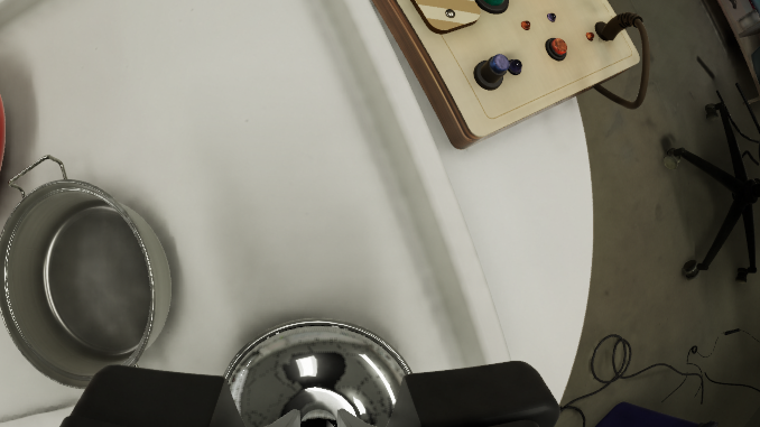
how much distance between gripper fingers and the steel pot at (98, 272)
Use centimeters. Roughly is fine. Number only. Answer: 14
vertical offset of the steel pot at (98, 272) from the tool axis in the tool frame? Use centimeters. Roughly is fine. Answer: 3 up
